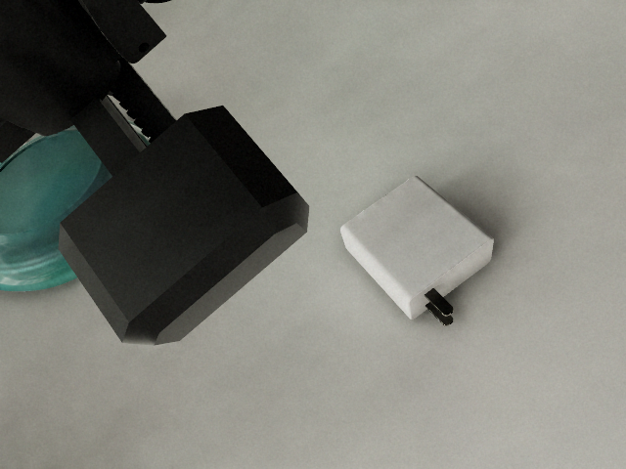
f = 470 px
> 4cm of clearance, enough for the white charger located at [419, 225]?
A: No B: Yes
A
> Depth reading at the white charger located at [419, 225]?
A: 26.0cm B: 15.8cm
A
